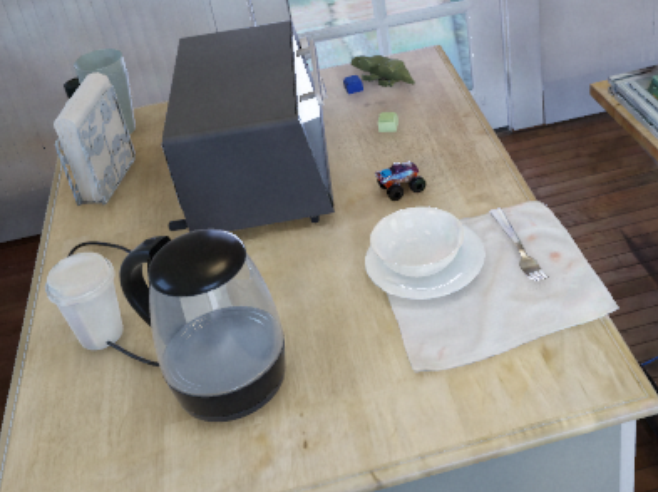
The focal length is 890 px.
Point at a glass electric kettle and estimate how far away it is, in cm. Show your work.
Location: (228, 374)
Edge pixels: (170, 237), (251, 406)
Size in the image = √((251 - 170)² + (406 - 237)²) = 187 px
True size ≈ 23.0 cm
Depth = focal length · true size / size in the image = 890 · 23.0 / 187 = 109.5 cm
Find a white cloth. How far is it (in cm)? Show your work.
Location: (546, 307)
Edge pixels: (395, 317), (579, 250)
Size in the image = √((579 - 395)² + (317 - 250)²) = 196 px
True size ≈ 28.5 cm
Depth = focal length · true size / size in the image = 890 · 28.5 / 196 = 129.4 cm
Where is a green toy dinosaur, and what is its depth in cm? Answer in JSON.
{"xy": [390, 72], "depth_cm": 176.0}
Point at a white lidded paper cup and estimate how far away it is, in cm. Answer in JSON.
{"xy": [97, 328], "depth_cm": 121.3}
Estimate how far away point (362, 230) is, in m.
1.40
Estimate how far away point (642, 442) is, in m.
2.07
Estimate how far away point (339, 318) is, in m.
1.24
